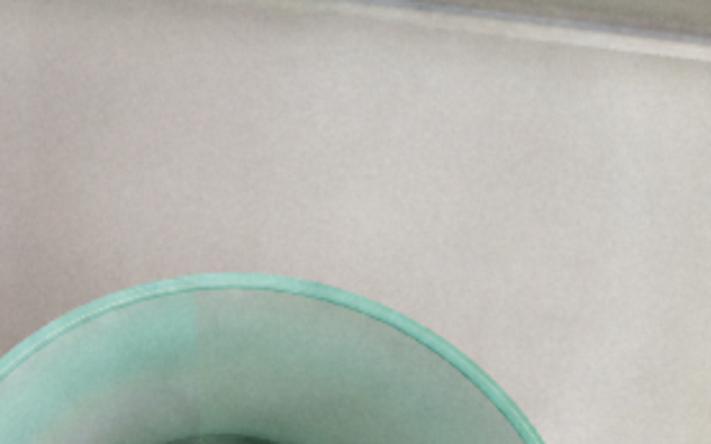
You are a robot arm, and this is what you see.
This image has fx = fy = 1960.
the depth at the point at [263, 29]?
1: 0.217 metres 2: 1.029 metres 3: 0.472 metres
1
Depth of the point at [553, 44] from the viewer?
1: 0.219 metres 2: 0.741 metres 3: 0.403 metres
1
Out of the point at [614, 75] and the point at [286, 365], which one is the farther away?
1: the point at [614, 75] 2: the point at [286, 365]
1
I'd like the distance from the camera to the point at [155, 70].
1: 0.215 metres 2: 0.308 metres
1
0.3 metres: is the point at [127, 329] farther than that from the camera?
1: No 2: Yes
1
